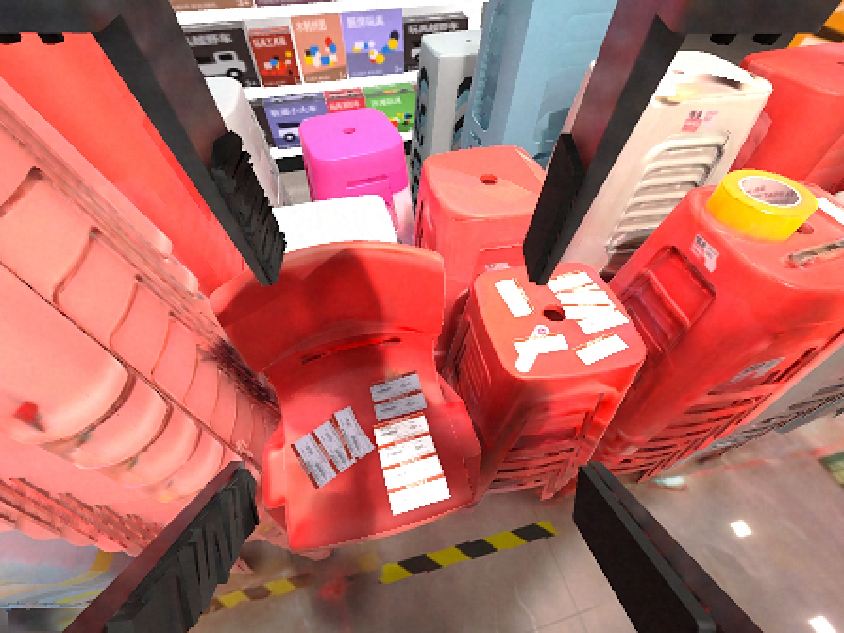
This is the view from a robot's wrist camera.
the spot at (597,152) vertical alignment error from the tool axis, hand camera:
up 9.5 cm
side offset from the jaws to the spot at (597,152):
right 4.7 cm
TCP advance needed to reach the spot at (597,152):
0.6 cm
